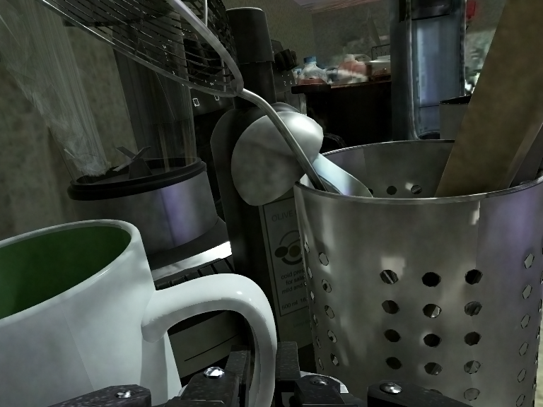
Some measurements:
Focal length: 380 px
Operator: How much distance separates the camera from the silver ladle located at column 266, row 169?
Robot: 7.1 in.
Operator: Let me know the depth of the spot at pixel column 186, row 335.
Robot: 11.4 in.
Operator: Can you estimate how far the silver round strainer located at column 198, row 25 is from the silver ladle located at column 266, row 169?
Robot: 3.3 in.
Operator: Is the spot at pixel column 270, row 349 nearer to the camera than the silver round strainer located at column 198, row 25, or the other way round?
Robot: The silver round strainer located at column 198, row 25.
